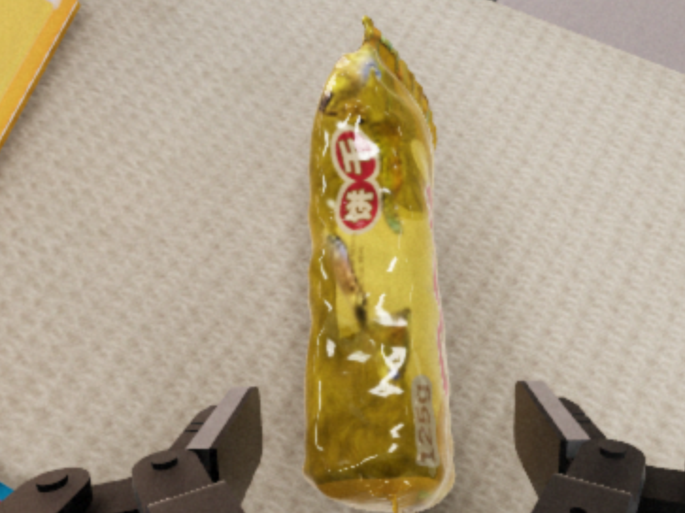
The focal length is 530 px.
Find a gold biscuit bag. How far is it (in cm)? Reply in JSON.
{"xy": [348, 436], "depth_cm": 15.7}
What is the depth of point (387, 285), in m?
0.172
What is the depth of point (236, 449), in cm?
12.5
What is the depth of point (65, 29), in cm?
28.8
